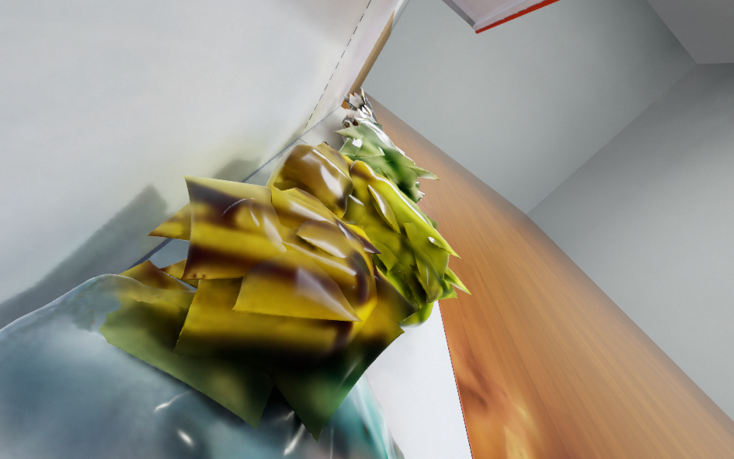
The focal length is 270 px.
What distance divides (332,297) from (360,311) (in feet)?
0.113

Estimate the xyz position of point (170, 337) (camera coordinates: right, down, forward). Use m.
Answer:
(-0.083, 0.046, 0.111)

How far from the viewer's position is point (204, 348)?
0.112 metres

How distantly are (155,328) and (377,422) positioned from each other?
0.147m

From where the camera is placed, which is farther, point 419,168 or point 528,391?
point 528,391

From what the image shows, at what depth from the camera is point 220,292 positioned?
114 mm

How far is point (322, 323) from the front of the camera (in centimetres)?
13.2

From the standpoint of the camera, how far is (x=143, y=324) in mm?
109

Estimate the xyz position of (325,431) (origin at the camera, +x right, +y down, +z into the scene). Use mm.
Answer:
(-21, 104, 134)

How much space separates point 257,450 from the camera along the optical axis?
0.373 feet

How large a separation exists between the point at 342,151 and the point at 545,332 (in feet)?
3.905

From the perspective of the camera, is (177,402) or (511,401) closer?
(177,402)

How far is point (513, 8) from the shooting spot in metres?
0.739

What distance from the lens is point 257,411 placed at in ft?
0.378

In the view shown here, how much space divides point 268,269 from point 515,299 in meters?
1.367

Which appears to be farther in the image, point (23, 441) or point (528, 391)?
point (528, 391)

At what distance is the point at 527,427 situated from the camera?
619 mm
